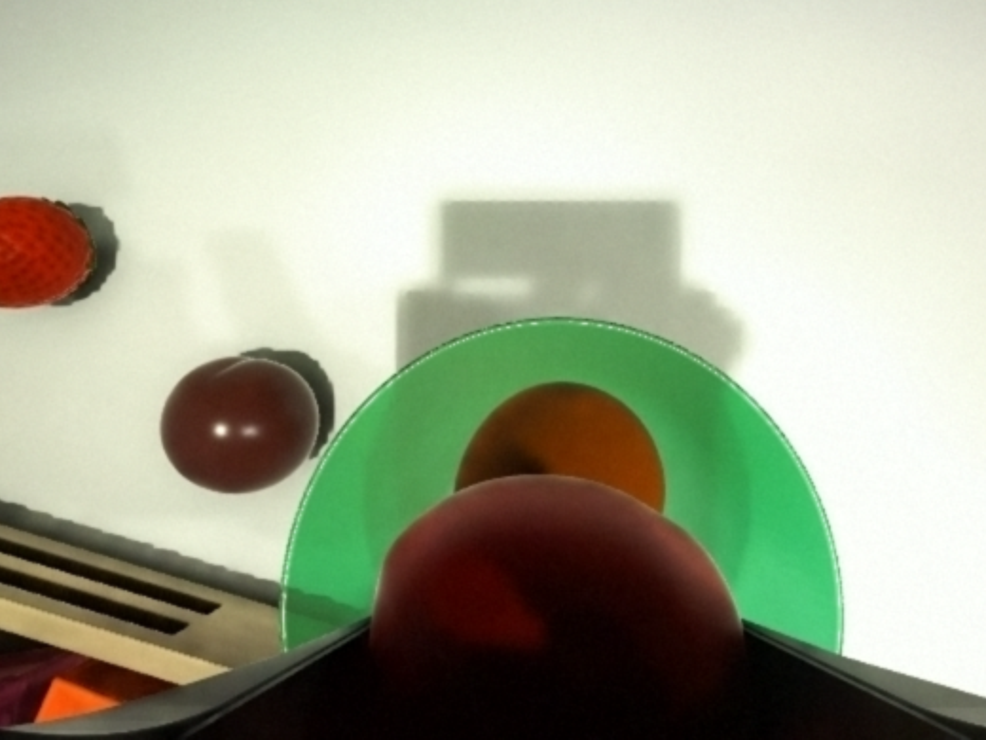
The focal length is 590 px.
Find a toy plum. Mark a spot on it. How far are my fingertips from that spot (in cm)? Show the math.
Where the fingertips would meet: at (549, 633), depth ≈ 12.2 cm
Toy plum: at (220, 405), depth ≈ 20.1 cm
Forward = object depth − fingertip depth = 20.1 − 12.2 = 7.9 cm
Right of the fingertips ≈ -11.0 cm
Down from the fingertips ≈ -3.7 cm
Straight-line distance = √(forward² + right² + down²) = √(7.9² + (-11.0)² + (-3.7)²) = 14.0 cm
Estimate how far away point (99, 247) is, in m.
0.26
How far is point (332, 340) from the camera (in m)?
0.25
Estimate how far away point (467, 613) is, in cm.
9.2
